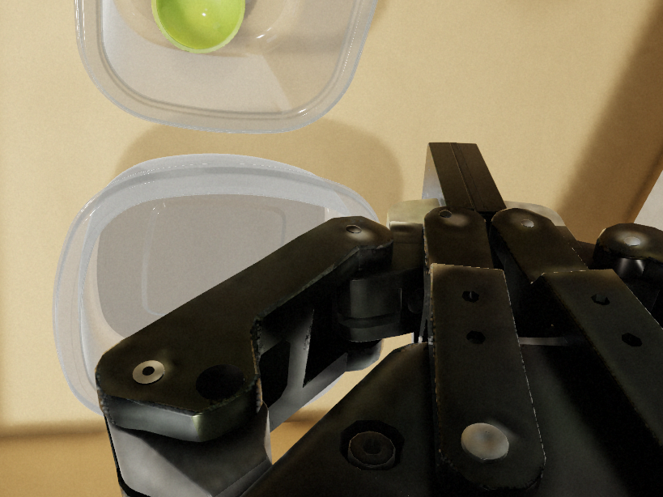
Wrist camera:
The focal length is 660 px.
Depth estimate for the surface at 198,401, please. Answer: Maybe 84 mm.
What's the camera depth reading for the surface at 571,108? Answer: Close to 401 mm.
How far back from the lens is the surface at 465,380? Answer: Close to 83 mm.
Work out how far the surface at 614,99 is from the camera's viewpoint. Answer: The surface at 614,99 sits about 406 mm away.
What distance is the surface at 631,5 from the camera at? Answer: About 372 mm.
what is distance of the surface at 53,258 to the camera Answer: Depth: 357 mm.
